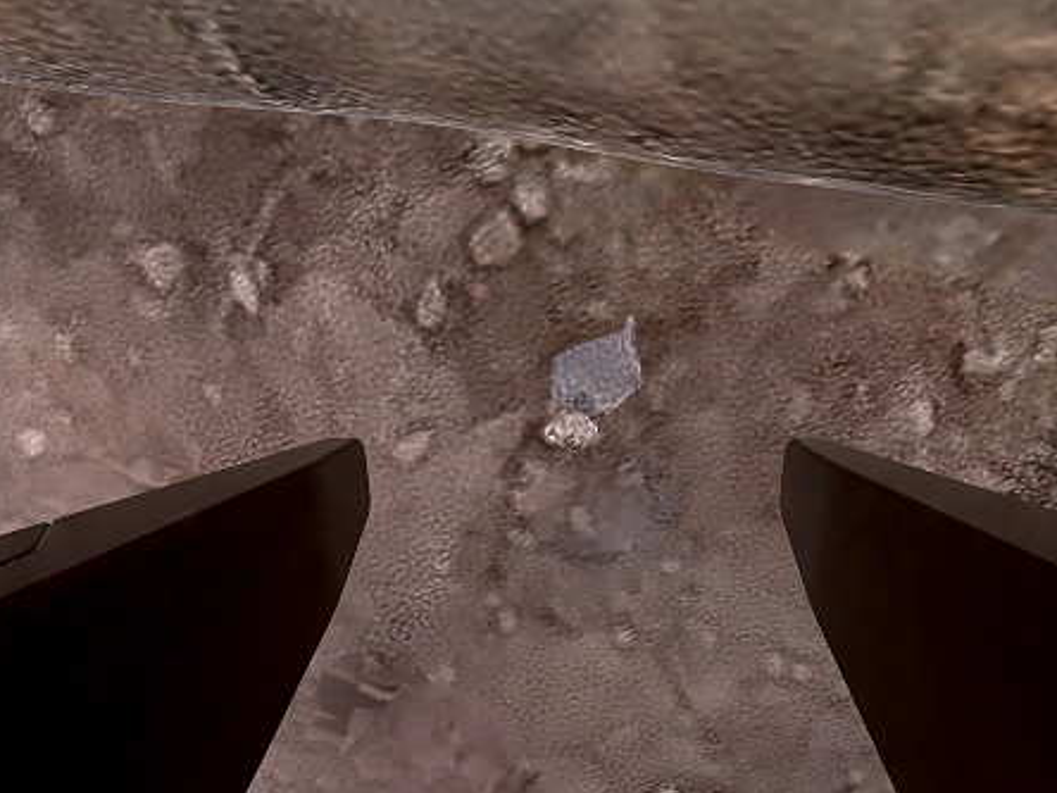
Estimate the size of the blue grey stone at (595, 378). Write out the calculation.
True size ≈ 2.2 cm
Edge pixels: (555, 400), (639, 355)
Apparent size = √((639 - 555)² + (400 - 355)²) = 95 px
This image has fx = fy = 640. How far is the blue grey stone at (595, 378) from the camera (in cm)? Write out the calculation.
Distance from the camera = focal length × true size / apparent size = 640 × 2.2 / 95 = 14.8 cm
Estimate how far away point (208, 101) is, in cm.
10.0
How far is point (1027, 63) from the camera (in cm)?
6.7
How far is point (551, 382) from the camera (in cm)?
14.8
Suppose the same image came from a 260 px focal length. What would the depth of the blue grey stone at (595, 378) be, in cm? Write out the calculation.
Distance from the camera = focal length × true size / apparent size = 260 × 2.2 / 95 = 6.0 cm
